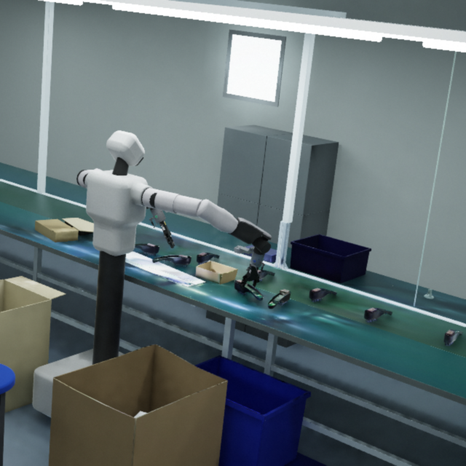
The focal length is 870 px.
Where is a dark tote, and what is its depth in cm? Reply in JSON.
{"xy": [321, 256], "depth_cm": 465.1}
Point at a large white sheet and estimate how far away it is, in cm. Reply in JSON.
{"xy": [138, 259], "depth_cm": 464.4}
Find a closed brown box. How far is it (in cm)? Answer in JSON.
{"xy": [49, 226], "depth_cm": 489.6}
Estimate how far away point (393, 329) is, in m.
4.020
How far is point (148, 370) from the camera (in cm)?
424.3
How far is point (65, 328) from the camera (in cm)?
560.2
